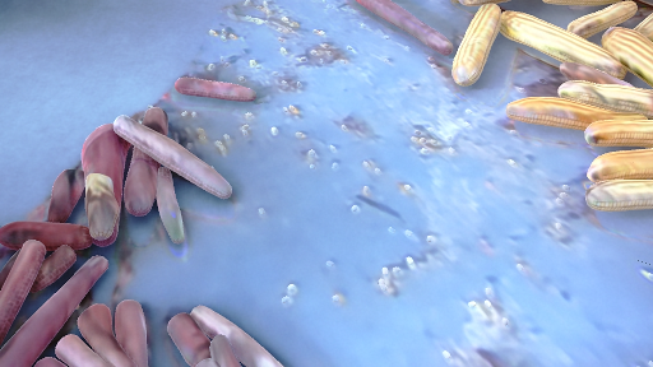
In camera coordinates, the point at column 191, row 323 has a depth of 0.733 metres.
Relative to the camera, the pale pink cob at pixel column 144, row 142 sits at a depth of 0.842 metres.
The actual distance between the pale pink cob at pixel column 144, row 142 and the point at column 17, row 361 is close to 0.291 metres.
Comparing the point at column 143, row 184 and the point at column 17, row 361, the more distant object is the point at column 143, row 184.
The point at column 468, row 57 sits 0.986 metres from the camera.
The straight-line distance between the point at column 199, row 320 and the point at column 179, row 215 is 0.142 metres.
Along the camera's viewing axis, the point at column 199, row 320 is 0.737 metres out.
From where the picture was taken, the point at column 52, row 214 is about 0.806 metres away.
